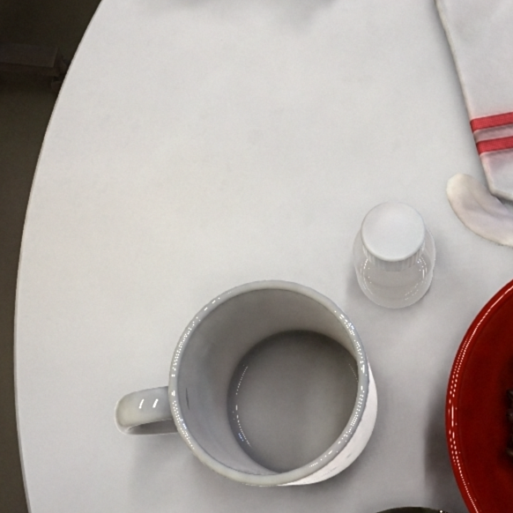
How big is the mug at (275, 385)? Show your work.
Physical span ≈ 9.7 cm
Edge pixels: (177, 343), (373, 428)
Span in pixels = √((373 − 177)² + (428 − 343)²) = 214 px
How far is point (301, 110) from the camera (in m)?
0.43
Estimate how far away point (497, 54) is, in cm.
41.4
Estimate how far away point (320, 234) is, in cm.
40.2
